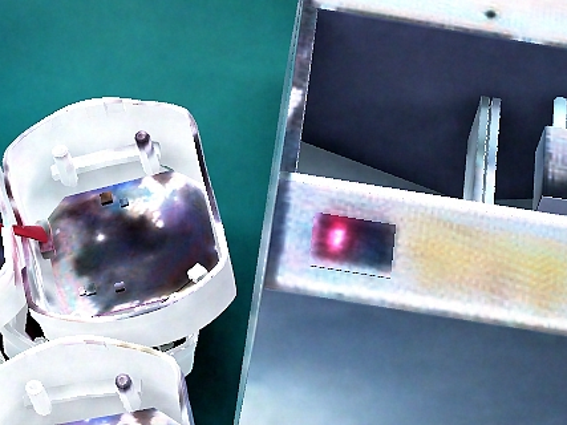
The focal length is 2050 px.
Tell me the distance from the camera to the white housing located at (140, 239). Roughly is fine.
0.69 m
What's the depth of the spot at (461, 400) in this frame? Roughly is fine.
0.60 m
Seen from the camera, which is farther off, the spot at (226, 63) or the spot at (259, 320)?
The spot at (226, 63)
How long would a straight line from the spot at (45, 307) to the white housing located at (140, 239) be? Roughly is fine.
0.04 m
Do you think the spot at (45, 307) or the spot at (538, 271) is closer to the camera?
The spot at (538, 271)
What's the z-distance of the spot at (538, 105) from the camera? Roughly is fine.
0.64 m
